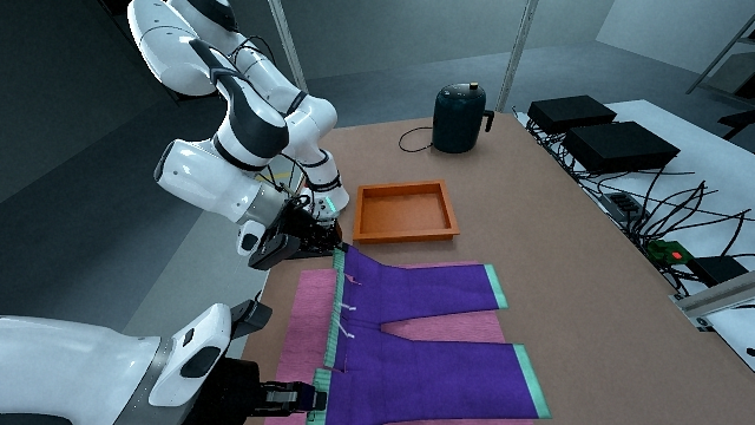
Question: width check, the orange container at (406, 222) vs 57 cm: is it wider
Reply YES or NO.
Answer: NO.

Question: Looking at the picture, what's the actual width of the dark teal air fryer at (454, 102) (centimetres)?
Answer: About 26.6 cm.

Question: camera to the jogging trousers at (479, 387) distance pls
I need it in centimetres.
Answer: About 44.6 cm.

